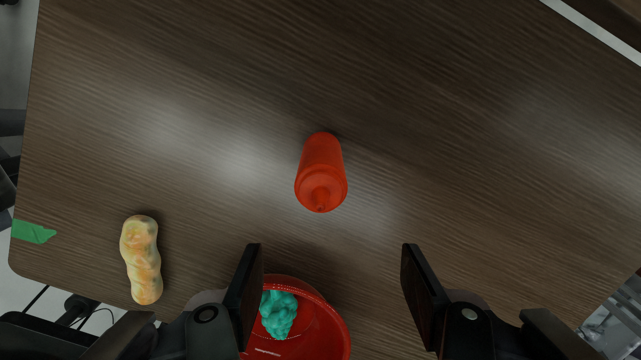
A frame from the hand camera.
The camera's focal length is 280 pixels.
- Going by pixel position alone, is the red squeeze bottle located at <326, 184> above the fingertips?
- yes
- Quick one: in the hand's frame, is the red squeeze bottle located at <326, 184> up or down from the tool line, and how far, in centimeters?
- 2.0 cm up
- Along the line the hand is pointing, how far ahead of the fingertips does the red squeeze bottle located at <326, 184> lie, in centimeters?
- 4.4 cm
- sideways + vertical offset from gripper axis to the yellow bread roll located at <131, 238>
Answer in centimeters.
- 18.1 cm left / 5.8 cm down
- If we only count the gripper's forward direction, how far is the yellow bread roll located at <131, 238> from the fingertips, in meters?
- 0.111 m
